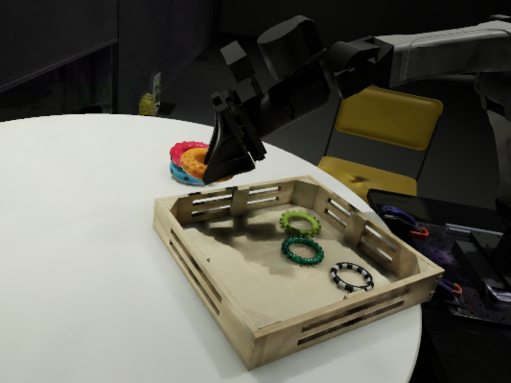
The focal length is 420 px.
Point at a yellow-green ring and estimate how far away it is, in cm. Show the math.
Pixel: (300, 232)
Endpoints: (278, 221), (321, 226)
Size in the image = sqrt((321 - 278)**2 + (226 - 221)**2) = 43 px
Real size ~ 6.9 cm
Distance = focal length * real size / size in the image = 420 * 6.9 / 43 = 67.4 cm
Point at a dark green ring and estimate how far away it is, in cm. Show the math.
Pixel: (316, 248)
Endpoints: (281, 245), (323, 257)
Size in the image = sqrt((323 - 281)**2 + (257 - 245)**2) = 44 px
Real size ~ 6.3 cm
Distance = focal length * real size / size in the image = 420 * 6.3 / 44 = 60.1 cm
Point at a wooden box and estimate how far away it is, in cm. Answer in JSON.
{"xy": [283, 298], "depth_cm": 55.5}
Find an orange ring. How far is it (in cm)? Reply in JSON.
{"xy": [189, 158], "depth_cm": 63.7}
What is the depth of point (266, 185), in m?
0.723
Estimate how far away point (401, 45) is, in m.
0.533
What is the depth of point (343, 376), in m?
0.461
